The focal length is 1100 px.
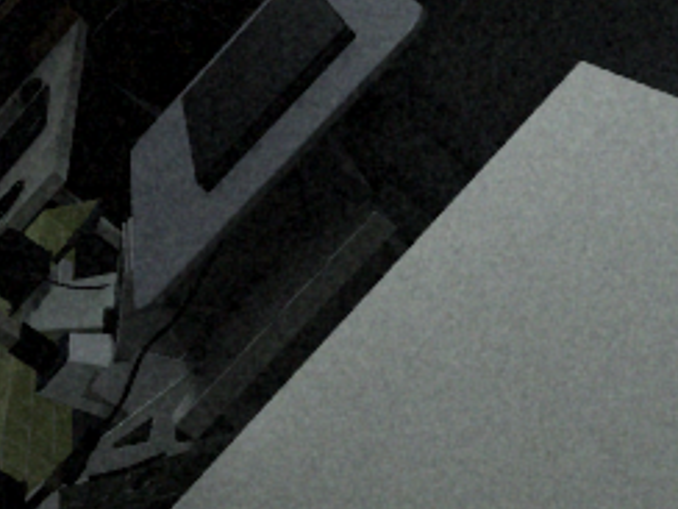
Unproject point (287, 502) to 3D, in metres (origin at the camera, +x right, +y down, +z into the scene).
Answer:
(-0.038, 0.180, 0.806)

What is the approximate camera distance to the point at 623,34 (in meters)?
2.425

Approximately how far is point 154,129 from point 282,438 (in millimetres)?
766

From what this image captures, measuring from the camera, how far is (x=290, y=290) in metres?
1.210

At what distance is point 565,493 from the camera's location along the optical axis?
0.608 meters

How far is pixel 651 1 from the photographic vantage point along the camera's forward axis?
7.959 feet

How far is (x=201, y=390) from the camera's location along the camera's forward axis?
48.30 inches

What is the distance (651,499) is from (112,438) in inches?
30.22

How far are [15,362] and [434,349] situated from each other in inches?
37.08

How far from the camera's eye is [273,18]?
1.345 m

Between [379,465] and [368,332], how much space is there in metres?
0.147

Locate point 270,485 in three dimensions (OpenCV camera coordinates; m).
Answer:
(-0.052, 0.175, 0.838)

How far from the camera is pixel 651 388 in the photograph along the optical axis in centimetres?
61.0

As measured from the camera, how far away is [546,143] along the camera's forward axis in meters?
0.850

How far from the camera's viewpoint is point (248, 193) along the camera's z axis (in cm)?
108.2

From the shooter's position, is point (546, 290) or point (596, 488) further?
point (546, 290)

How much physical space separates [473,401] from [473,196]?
0.715ft

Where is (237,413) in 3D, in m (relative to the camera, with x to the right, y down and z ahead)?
(-0.119, 0.185, 1.286)

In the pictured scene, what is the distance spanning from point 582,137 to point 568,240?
0.104 meters
